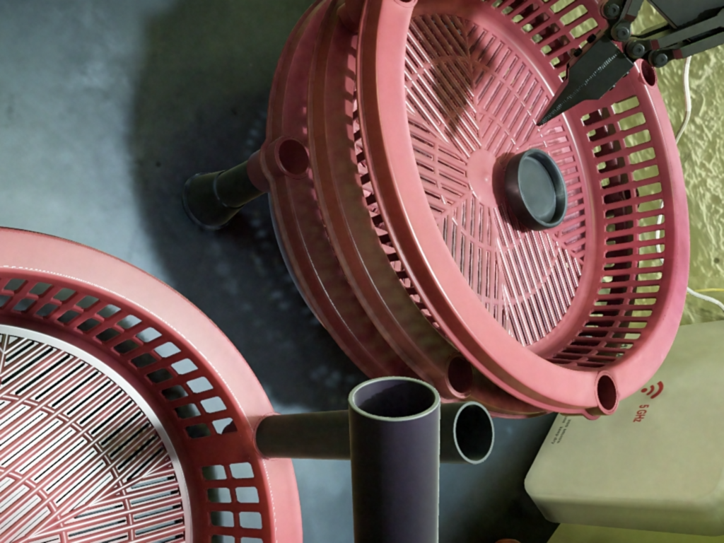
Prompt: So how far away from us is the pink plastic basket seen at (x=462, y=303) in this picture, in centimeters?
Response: 35.0 centimeters.

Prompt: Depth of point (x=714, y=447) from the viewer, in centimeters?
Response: 53.1 centimeters.

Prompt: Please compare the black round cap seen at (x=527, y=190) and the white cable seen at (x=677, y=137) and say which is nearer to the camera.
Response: The black round cap.

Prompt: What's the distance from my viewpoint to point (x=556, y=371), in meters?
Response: 0.389 meters.

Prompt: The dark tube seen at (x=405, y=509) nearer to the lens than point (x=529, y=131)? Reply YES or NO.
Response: YES.

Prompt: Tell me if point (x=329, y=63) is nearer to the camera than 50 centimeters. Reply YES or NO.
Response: YES.

